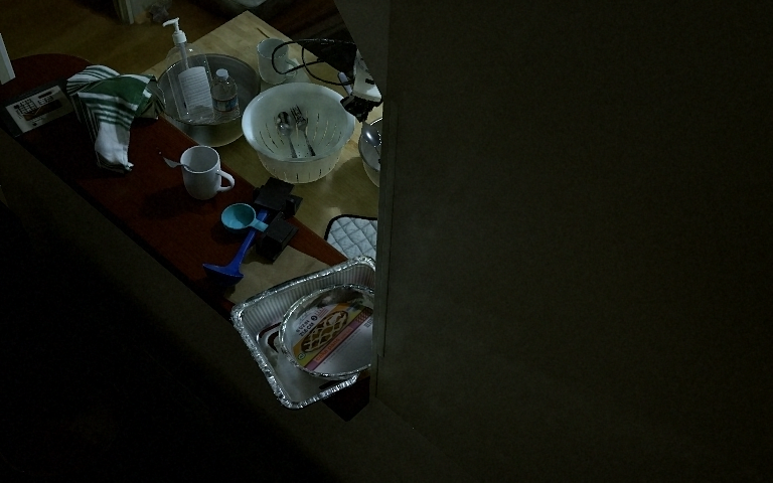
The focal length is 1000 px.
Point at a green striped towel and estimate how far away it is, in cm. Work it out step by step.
Location: (123, 95)
Endpoints: (87, 128), (163, 95)
Span in pixels = √((163 - 87)² + (128 - 95)²) = 83 px
Actual span ≈ 18.6 cm
Distance = focal length · actual span / span in pixels = 1000 · 18.6 / 83 = 224.1 cm
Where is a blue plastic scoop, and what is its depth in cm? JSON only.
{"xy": [275, 200], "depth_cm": 213.1}
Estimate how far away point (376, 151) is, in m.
2.401
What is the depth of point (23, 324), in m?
2.695
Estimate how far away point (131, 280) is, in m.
2.546
